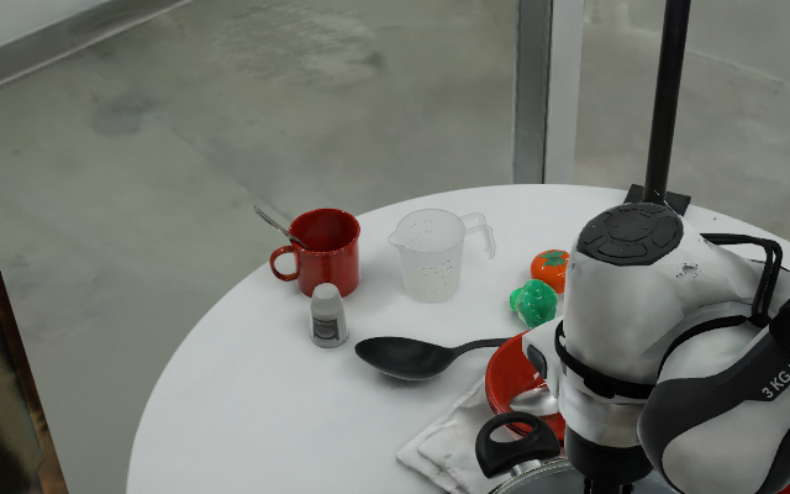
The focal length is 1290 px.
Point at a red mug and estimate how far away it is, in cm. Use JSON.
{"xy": [325, 264], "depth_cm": 151.4}
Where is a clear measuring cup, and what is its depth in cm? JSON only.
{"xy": [437, 258], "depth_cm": 149.1}
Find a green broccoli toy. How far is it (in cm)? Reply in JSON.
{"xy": [538, 310], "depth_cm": 148.3}
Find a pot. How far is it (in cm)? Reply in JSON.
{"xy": [526, 450], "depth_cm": 122.8}
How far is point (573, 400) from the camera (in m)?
0.945
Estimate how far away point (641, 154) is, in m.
2.968
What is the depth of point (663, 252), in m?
0.845
